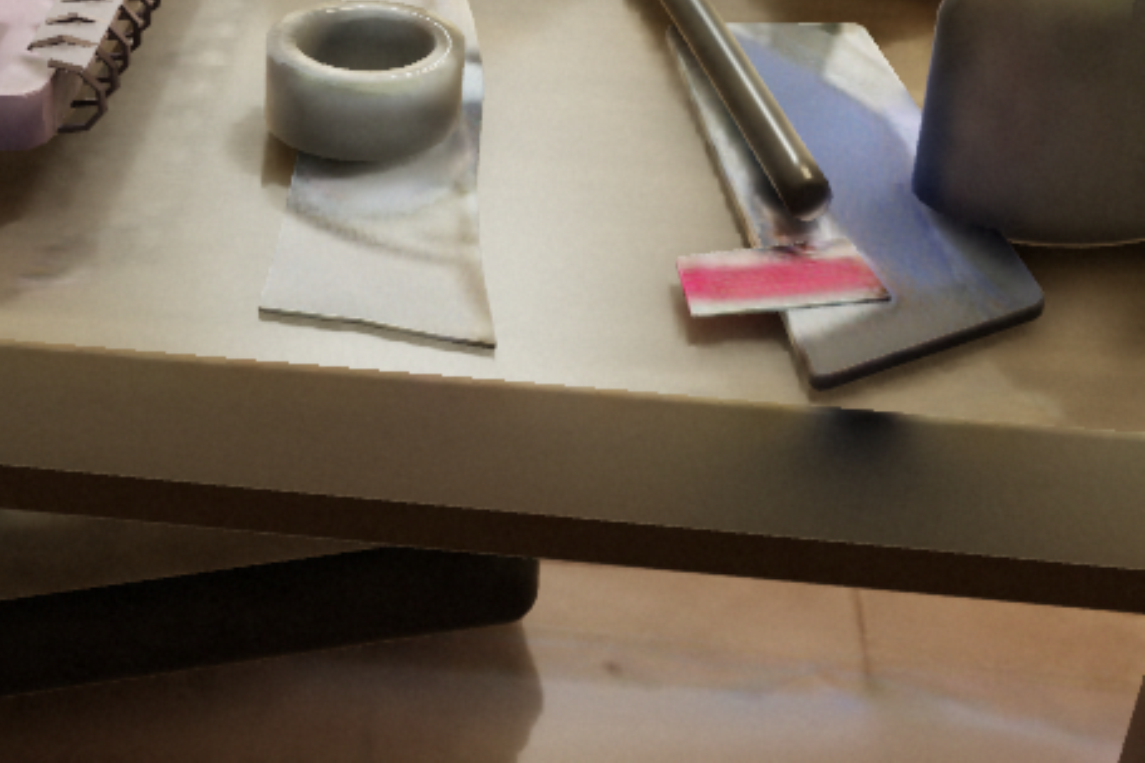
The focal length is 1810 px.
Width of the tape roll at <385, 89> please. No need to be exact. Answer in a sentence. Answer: The breadth of the tape roll at <385, 89> is about 3 cm.
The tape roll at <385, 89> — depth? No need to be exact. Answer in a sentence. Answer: The distance between the lens and the tape roll at <385, 89> is 31 cm.
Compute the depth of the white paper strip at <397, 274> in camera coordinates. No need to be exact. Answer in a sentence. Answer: The scene depth at the white paper strip at <397, 274> is 29 cm.
